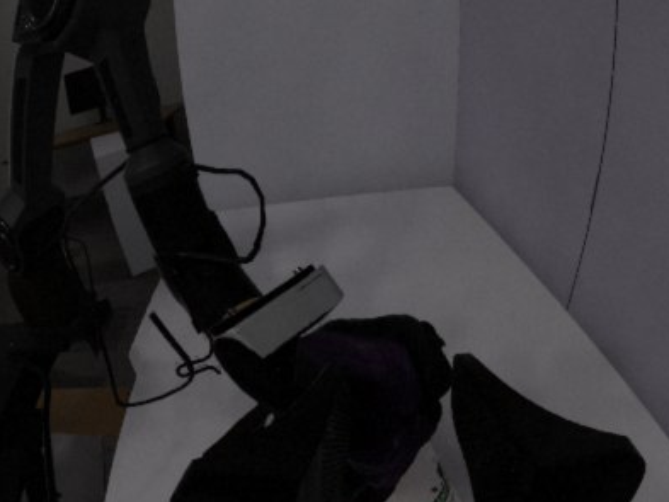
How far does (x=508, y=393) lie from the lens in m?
0.08

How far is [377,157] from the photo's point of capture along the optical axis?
0.80 metres

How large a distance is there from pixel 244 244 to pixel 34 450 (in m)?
0.48

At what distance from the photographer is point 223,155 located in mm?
764

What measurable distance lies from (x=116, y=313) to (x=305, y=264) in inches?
62.35

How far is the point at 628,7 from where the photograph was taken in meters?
0.25

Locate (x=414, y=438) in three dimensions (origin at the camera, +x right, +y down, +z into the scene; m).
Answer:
(0.028, 0.070, 0.130)

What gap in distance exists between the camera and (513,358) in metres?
0.40

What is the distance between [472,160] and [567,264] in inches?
13.48

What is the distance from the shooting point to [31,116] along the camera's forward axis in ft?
0.89

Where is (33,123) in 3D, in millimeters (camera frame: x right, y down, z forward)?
(-292, -116, 278)

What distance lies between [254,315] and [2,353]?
52.1cm

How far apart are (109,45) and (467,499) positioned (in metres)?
0.45

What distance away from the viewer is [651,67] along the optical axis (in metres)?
0.24

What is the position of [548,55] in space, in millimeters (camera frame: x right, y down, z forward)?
(274, -261, 406)

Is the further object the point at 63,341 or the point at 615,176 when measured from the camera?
the point at 63,341

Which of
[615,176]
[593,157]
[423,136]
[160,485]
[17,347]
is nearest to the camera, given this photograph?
[160,485]

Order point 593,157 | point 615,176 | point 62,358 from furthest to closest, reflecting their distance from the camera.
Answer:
point 62,358
point 593,157
point 615,176

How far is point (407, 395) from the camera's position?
107mm

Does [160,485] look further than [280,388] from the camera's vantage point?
Yes

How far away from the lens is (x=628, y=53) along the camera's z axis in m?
0.27

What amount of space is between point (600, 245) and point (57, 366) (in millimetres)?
1995

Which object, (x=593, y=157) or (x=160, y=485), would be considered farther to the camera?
(x=593, y=157)
